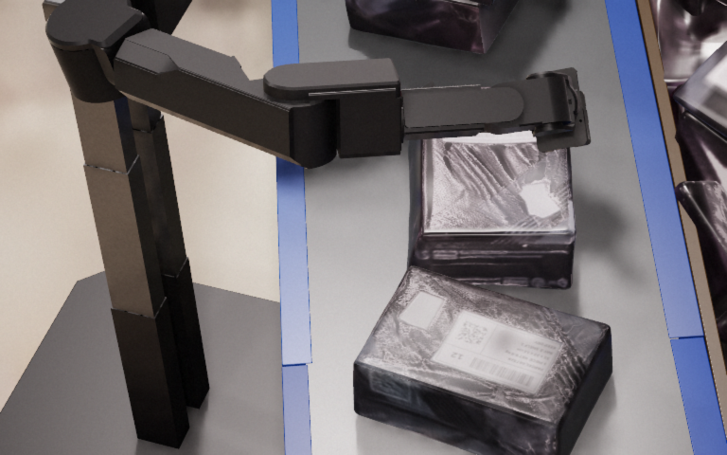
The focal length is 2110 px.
Can you tell how far the boxy black parcel @ (x=506, y=374) is from the camera? Measure in m. Number only. 2.79
depth of the spot at (x=534, y=431)
Measure in m. Number only. 2.75
Let me know the depth of the spot at (x=514, y=27). Measure in m. Number only. 3.43
Estimate the real-world distance between the spot at (x=408, y=230) and the spot at (x=488, y=71). Measure in m. Number only. 0.37
At what distance from the camera does the spot at (x=488, y=71) appear? Measure in m. Number only. 3.36
Please give distance of the spot at (x=43, y=367) from the boxy black parcel @ (x=506, y=374). Measure in m. Number only. 1.33
